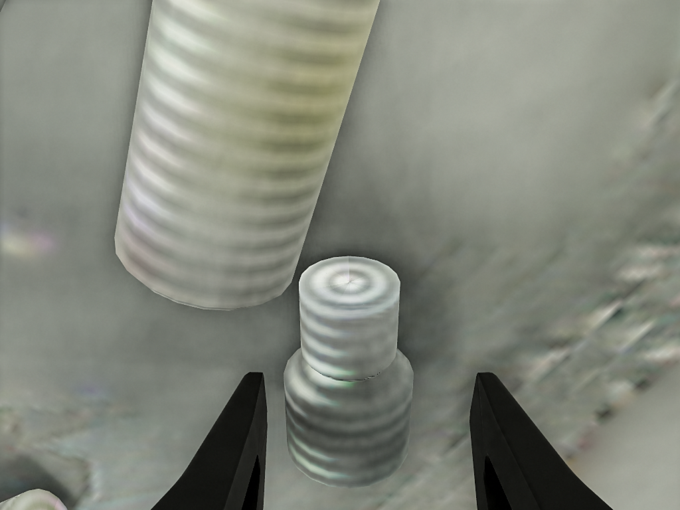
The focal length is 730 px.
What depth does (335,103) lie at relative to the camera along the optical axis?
0.098 meters

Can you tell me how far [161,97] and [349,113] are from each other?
0.037 m

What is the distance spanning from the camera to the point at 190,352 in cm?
14.7

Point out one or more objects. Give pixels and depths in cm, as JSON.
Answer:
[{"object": "small white bottle", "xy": [337, 388], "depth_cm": 12.6}]

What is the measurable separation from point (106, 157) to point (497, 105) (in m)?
0.067

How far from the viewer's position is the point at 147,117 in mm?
97

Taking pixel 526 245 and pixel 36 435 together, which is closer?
pixel 526 245

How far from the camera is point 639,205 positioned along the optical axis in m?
0.131

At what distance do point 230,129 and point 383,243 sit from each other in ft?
0.162

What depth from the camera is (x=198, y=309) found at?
141 mm

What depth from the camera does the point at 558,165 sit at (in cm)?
12.7

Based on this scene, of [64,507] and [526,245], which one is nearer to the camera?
[526,245]

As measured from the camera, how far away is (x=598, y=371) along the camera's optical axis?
151 millimetres

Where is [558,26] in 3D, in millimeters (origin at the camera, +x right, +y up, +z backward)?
(34, 36, -115)

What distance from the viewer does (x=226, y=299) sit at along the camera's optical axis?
0.107 m

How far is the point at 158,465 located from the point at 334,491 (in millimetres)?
40

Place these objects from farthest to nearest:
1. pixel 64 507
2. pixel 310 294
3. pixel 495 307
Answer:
1. pixel 64 507
2. pixel 495 307
3. pixel 310 294

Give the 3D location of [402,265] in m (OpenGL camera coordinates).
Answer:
(0.012, -0.002, -0.137)
